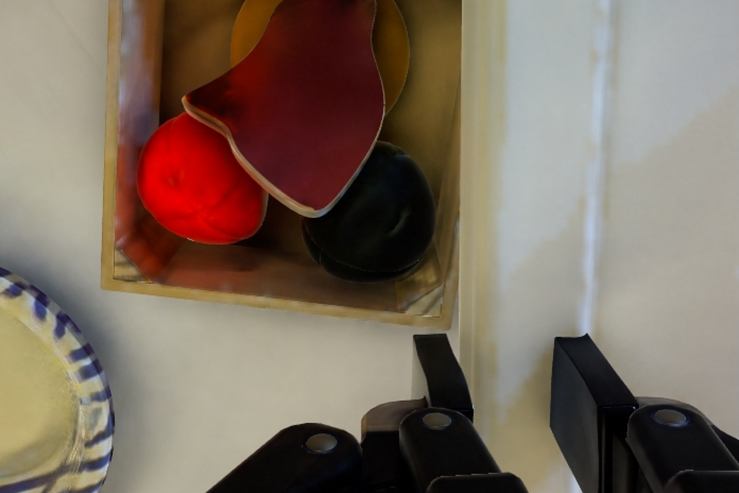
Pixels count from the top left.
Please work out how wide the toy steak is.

6.5cm

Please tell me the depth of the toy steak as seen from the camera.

28.6cm

